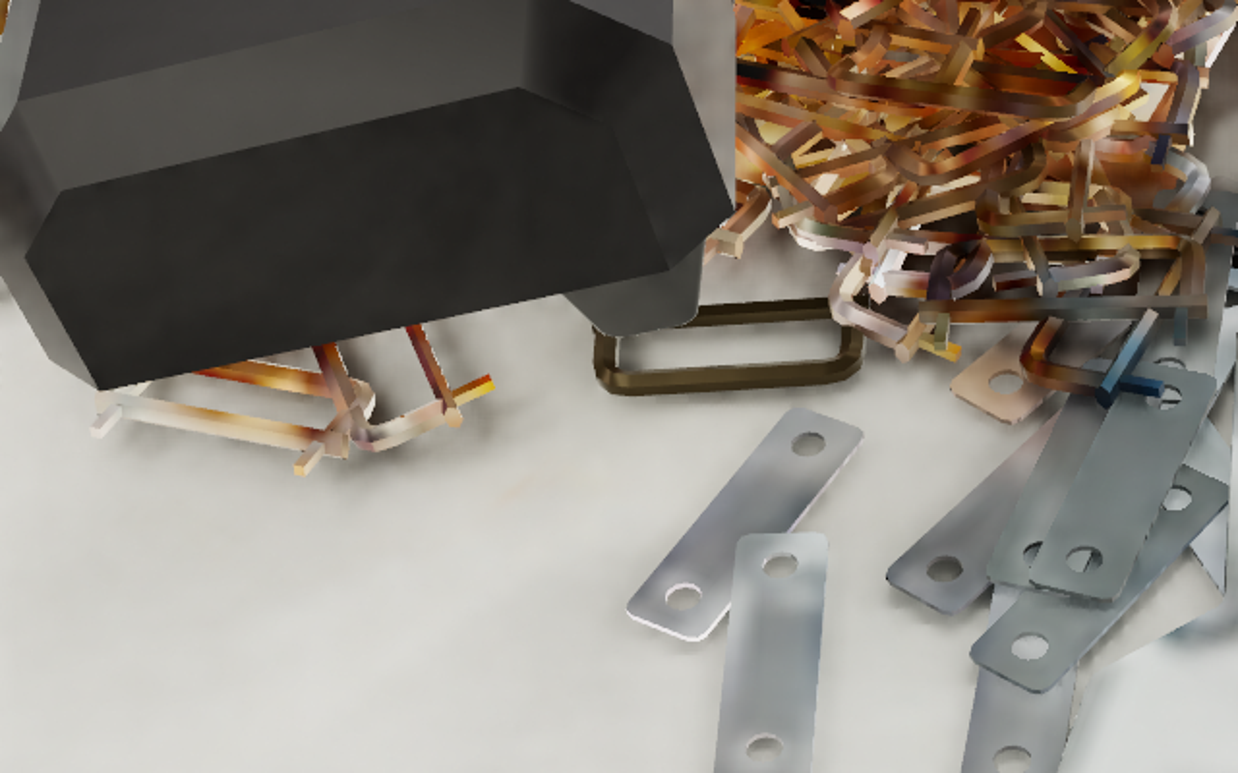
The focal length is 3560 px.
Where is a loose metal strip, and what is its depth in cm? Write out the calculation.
Pixel: (784, 704)
Edges: (725, 649), (820, 656)
Apparent span = sqrt((820 - 725)**2 + (656 - 649)**2) = 95 px
True span ~ 1.1 cm
Depth = focal length * true span / apparent span = 3560 * 1.1 / 95 = 41.2 cm
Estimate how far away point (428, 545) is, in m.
0.415
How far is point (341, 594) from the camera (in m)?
0.412
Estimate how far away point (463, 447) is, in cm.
42.7
